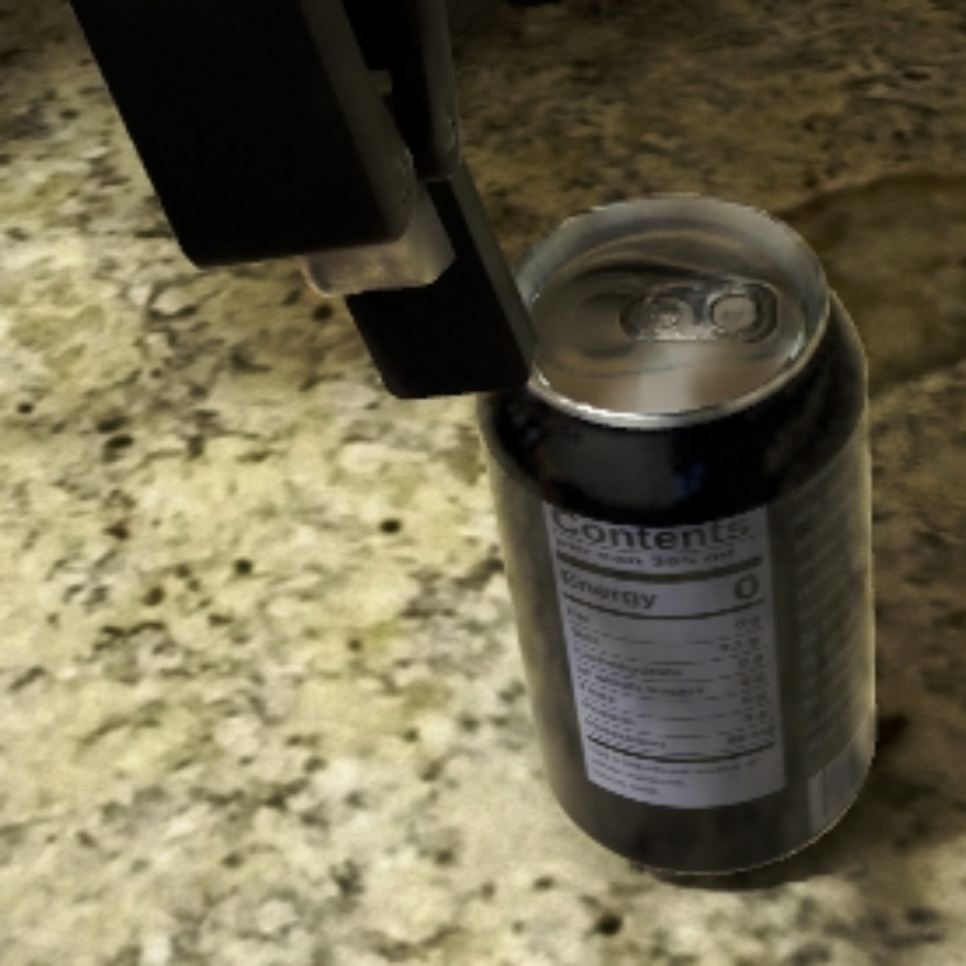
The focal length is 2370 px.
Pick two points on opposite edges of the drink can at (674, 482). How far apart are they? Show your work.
True size ≈ 12.7 cm
Endpoints: (664, 193), (689, 874)
Apparent size = √((689 − 664)² + (874 − 193)²) = 681 px
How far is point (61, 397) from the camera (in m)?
0.565
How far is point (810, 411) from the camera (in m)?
0.376
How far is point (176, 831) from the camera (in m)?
0.471
